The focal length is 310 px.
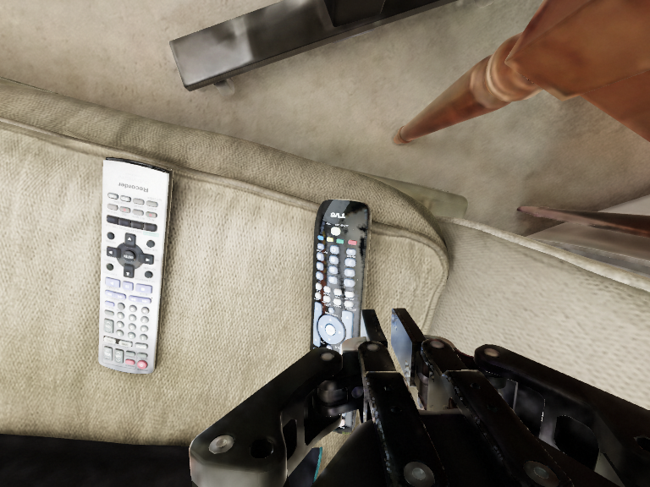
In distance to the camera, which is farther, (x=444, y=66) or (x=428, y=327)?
(x=444, y=66)

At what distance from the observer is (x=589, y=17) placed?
16.1 centimetres

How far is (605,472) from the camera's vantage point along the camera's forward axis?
0.268 feet

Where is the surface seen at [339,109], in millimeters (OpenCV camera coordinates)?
(32, -287, 664)

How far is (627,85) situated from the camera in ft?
0.633

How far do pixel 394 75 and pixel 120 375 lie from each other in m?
0.686

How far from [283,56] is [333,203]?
1.423 ft

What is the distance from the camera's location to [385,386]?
91 mm

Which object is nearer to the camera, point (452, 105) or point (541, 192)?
point (452, 105)

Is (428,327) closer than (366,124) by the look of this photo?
Yes

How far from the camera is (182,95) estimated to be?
0.654m

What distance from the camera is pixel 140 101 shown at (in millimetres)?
656

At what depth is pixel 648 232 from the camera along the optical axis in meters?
0.408

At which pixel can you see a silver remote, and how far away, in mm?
[132,307], 268 mm

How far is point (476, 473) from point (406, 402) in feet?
0.068

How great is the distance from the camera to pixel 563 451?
97mm

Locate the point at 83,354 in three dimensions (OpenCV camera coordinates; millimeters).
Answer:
(-225, 104, 290)

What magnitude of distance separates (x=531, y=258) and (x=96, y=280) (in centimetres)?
35.4
